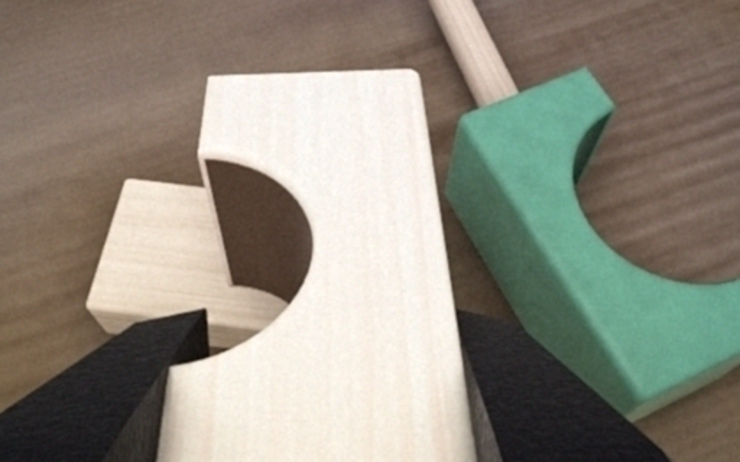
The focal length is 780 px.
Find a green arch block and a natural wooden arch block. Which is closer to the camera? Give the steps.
Green arch block: pixel (664, 351), depth: about 12.2 cm
Natural wooden arch block: pixel (362, 276), depth: about 8.2 cm
Compare the depths: 8.2 < 12.2
Closer: natural wooden arch block
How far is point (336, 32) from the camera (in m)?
0.189
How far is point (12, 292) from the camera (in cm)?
15.7
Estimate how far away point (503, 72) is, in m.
0.173
